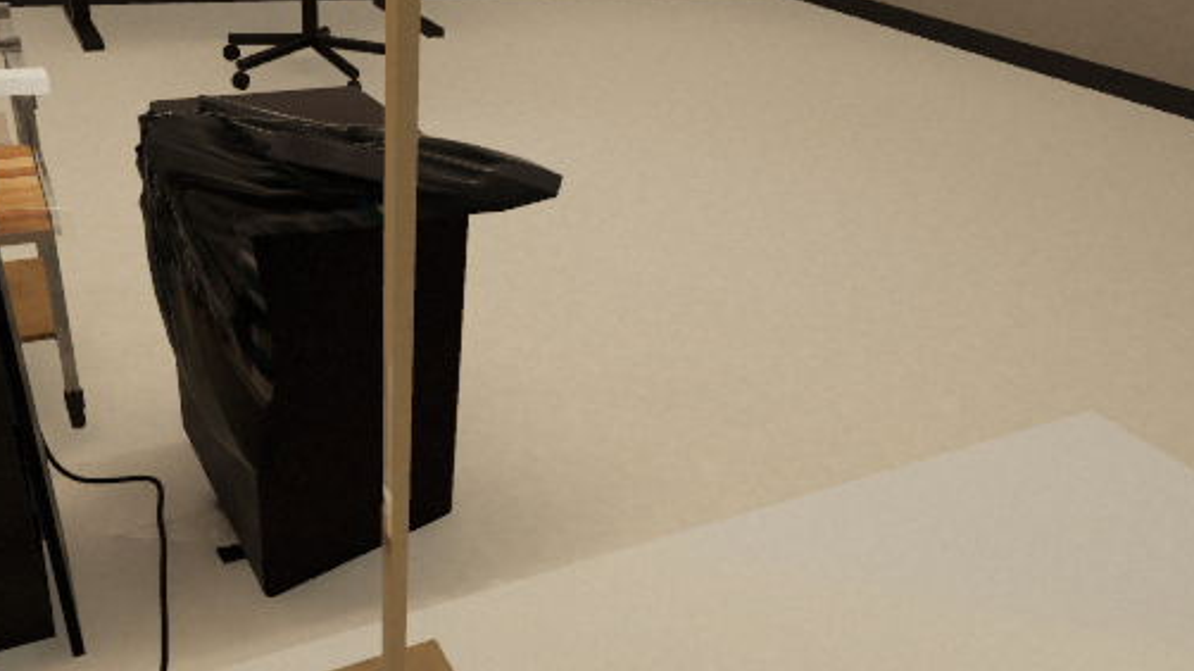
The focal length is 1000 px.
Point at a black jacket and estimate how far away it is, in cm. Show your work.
Location: (205, 162)
Edge pixels: (260, 109), (260, 456)
Size in the image = 456 − 109 = 347 px
Actual size ≈ 39.4 cm
Depth = focal length × actual size ÷ size in the image = 1000 × 39.4 ÷ 347 = 113.5 cm
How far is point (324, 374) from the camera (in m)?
1.176
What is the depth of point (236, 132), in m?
1.104
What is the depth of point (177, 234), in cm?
112.6
